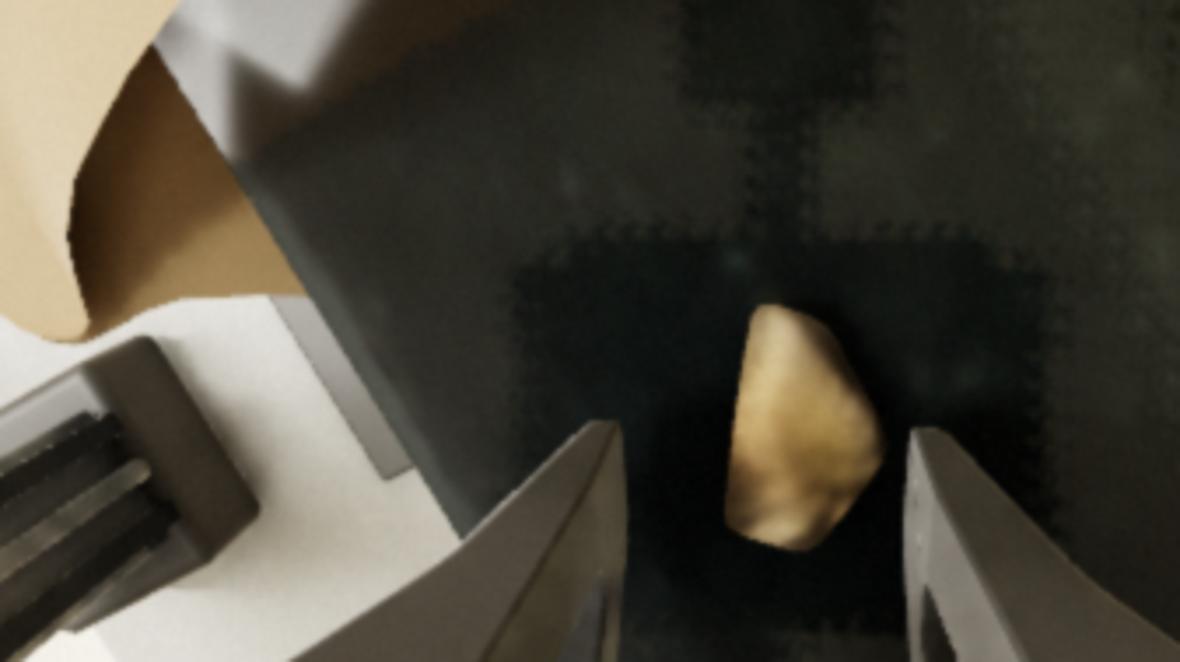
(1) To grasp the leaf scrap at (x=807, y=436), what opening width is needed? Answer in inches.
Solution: Around 0.6 in
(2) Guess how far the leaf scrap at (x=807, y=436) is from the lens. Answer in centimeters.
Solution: Around 11.8 cm
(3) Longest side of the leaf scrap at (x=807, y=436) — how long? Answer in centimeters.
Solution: Around 2.4 cm
